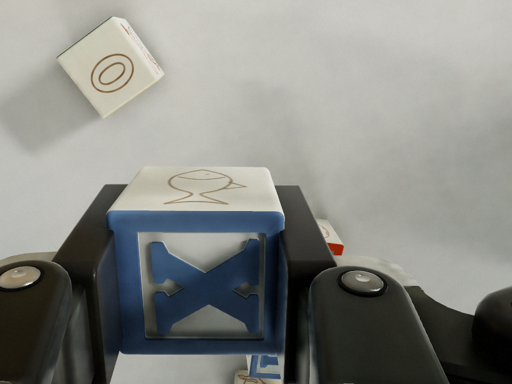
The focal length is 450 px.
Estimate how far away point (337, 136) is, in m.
0.225
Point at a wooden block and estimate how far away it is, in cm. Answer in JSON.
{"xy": [195, 235], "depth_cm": 7.6}
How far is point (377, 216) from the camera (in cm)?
23.9
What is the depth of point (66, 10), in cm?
20.5
